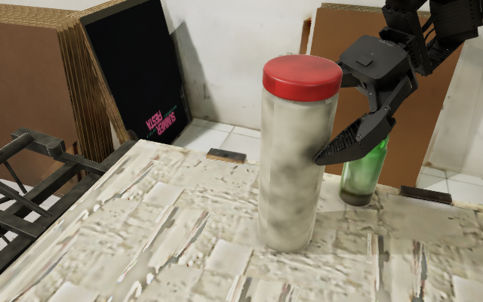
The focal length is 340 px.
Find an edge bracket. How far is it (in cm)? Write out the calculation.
Position in the image: (219, 155)
Edge pixels: (206, 153), (245, 159)
Size in the image = sqrt((245 - 206)^2 + (159 - 153)^2) = 39 px
Physical size: about 8.1 cm
Depth = focal length * physical size / size in the image = 340 * 8.1 / 39 = 70.6 cm
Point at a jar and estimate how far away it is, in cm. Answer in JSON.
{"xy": [288, 91], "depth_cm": 35.0}
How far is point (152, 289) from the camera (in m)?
0.452
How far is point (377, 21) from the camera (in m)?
1.454
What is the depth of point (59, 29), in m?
1.304
